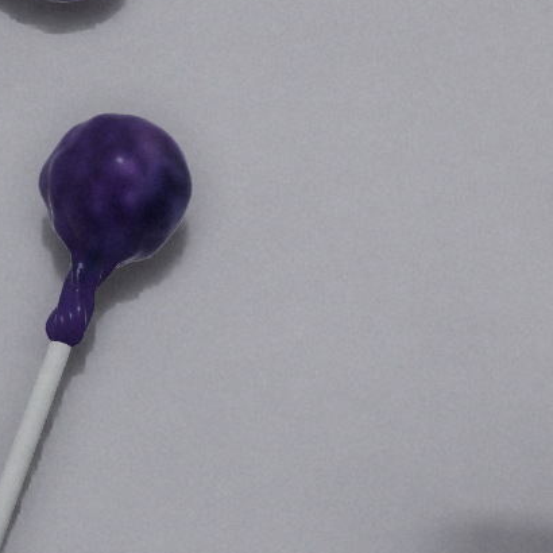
Prompt: Is point column 118, row 116 out past 8 cm from the camera?
Response: Yes

Prompt: What's the depth to point column 178, row 170? Report lengths in centimetres. Roughly is fine. Just the number.
Response: 17

Prompt: Now find how far point column 93, row 260 is from point column 118, row 116. Report lengths in centimetres. Roughly is fine. Just the number.
Response: 3

Prompt: Estimate the distance that separates point column 116, row 140 and point column 72, row 178. Report lengths in centimetres. Roughly is fine. Just the number.
Response: 1

Prompt: Give me the depth of point column 72, row 178. Report lengths in centimetres. Roughly is fine. Just the number.
Response: 17

Prompt: distance from point column 74, row 239 to point column 178, row 170? Report lengths in centimetres. Roughly is fine. Just the number.
Response: 2

